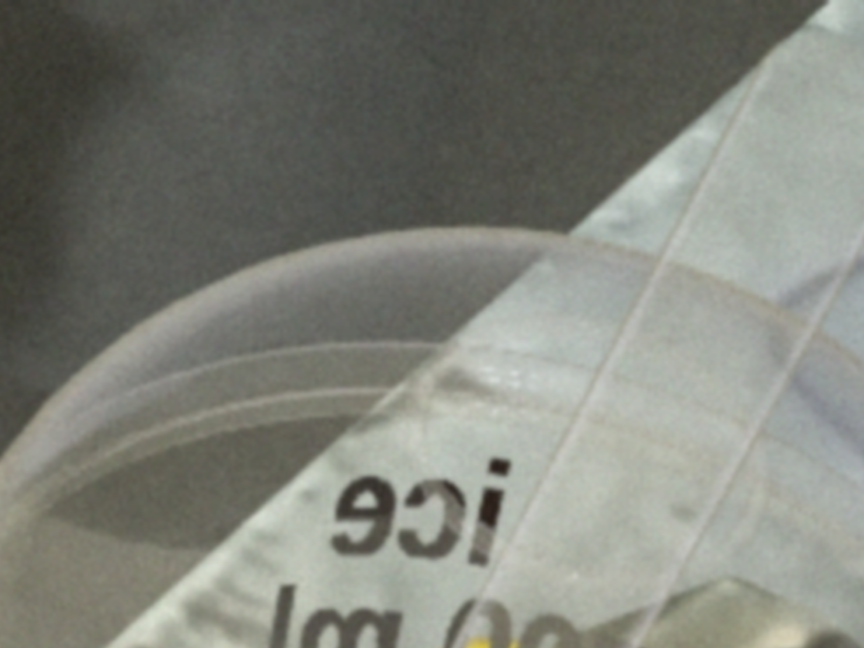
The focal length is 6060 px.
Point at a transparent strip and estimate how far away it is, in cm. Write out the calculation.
Pixel: (701, 394)
Opposite edges: (647, 275), (801, 357)
Size in pixels = √((801 − 647)² + (357 − 275)²) = 174 px
Physical size ≈ 1.1 cm
Distance from the camera = focal length × physical size ÷ size in pixels = 6060 × 1.1 ÷ 174 = 38.3 cm
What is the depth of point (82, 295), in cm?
99.5
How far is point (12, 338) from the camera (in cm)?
101.0
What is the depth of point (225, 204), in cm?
97.5
